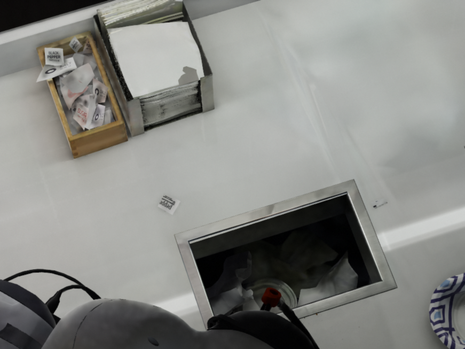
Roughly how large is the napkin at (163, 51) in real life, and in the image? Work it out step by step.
Actual span ≈ 12.2 cm
Edges: (119, 63), (195, 43)
Span in pixels = √((195 − 119)² + (63 − 43)²) = 79 px
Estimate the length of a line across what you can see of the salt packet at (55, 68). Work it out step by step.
Actual span ≈ 5.7 cm
Edges: (40, 73), (75, 63)
Span in pixels = √((75 − 40)² + (73 − 63)²) = 36 px
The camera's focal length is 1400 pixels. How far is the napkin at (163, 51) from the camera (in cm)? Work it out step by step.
Depth = focal length × actual span / span in pixels = 1400 × 12.2 / 79 = 216.2 cm
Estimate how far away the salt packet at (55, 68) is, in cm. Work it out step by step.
Depth = focal length × actual span / span in pixels = 1400 × 5.7 / 36 = 221.7 cm
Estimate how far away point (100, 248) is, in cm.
211.9
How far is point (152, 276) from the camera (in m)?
2.095
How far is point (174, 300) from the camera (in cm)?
207.7
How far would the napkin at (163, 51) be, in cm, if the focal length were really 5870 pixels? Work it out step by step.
Depth = focal length × actual span / span in pixels = 5870 × 12.2 / 79 = 906.5 cm
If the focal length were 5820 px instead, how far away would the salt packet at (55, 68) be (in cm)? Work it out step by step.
Depth = focal length × actual span / span in pixels = 5820 × 5.7 / 36 = 921.5 cm
